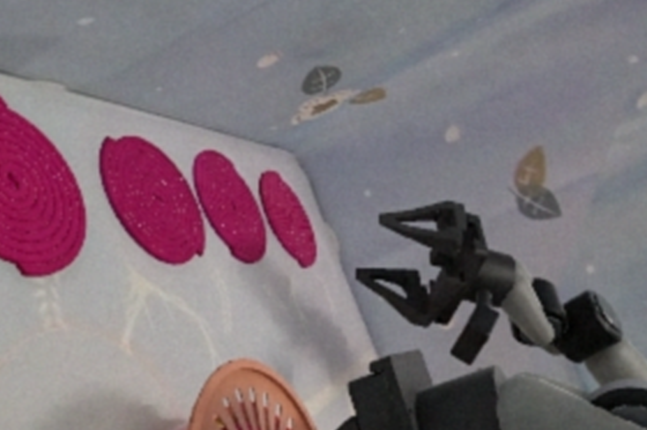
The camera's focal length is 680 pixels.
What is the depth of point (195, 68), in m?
0.58
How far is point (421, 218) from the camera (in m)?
0.66
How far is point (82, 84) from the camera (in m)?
0.53
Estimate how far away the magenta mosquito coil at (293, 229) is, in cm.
83.5
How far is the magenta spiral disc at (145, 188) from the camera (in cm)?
56.1
